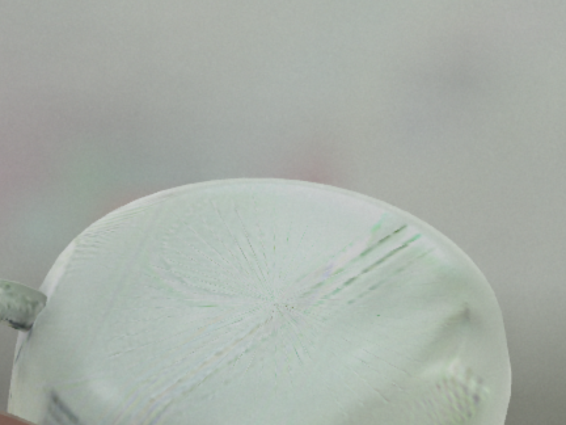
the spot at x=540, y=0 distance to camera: 115.9 cm.
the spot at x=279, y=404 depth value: 75.2 cm.
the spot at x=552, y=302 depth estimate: 124.7 cm.
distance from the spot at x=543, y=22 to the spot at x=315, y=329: 41.2 cm.
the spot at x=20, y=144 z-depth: 118.6 cm.
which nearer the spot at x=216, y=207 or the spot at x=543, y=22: The spot at x=216, y=207.
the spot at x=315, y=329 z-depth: 77.4 cm.
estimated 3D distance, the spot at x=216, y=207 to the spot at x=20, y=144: 38.6 cm.
